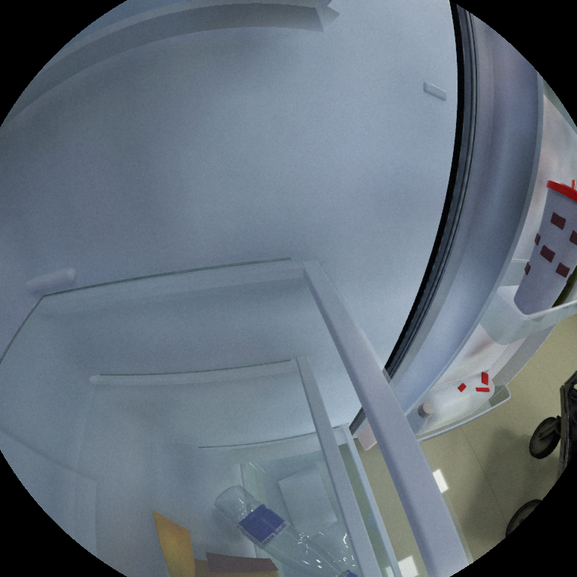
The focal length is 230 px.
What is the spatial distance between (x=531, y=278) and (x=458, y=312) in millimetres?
152

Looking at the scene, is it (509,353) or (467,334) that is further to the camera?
(509,353)

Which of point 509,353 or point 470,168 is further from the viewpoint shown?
point 509,353

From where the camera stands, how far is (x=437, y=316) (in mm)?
269

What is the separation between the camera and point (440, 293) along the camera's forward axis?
25.1cm

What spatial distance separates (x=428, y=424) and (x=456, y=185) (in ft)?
1.614

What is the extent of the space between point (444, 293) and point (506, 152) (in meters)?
0.192

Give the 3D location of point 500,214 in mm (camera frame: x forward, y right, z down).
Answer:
(148, 212, -74)

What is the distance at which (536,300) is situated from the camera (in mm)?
188

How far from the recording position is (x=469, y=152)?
146 mm

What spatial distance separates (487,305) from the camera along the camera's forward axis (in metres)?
0.187

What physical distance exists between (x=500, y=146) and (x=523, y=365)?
62.4 cm

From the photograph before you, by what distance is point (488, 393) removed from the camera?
0.374 metres

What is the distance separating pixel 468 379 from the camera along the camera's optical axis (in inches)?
16.43

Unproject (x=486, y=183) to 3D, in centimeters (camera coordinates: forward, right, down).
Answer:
(15.6, 20.7, -11.0)

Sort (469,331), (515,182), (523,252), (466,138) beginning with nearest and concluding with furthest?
(515,182), (466,138), (469,331), (523,252)

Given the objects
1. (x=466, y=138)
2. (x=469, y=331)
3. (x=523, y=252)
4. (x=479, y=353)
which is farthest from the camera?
(x=479, y=353)

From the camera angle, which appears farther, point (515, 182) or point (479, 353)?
point (479, 353)

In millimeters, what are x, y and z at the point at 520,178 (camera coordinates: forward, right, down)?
(113, 214, -102)

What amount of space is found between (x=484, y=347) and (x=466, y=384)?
10.1 centimetres

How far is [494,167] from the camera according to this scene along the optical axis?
13.9 cm

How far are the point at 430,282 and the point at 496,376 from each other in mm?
592

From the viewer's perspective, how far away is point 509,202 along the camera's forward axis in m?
0.134
